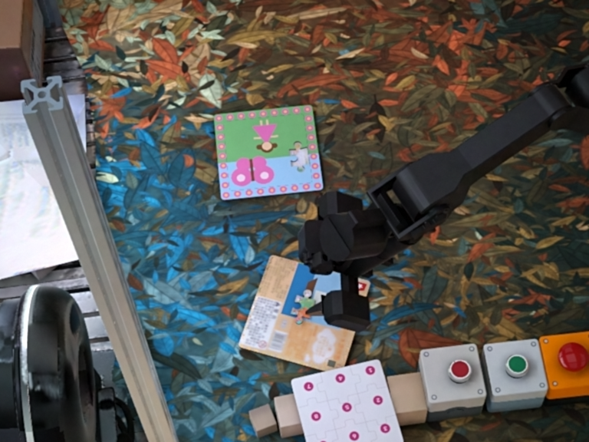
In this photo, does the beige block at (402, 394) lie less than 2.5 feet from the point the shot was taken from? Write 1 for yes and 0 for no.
0
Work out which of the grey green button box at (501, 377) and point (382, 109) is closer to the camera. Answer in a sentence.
Of the grey green button box at (501, 377) and point (382, 109), the one in front from the camera's view is the grey green button box at (501, 377).
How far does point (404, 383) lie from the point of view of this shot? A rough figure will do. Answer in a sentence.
The z-distance from the camera to point (404, 383) is 6 feet.
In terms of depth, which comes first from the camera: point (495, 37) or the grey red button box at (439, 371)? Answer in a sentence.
Of point (495, 37) and the grey red button box at (439, 371), nearest the camera position is the grey red button box at (439, 371).
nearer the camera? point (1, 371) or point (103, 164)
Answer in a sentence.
Weighing point (1, 371) against point (103, 164) for camera distance, the nearer is point (1, 371).
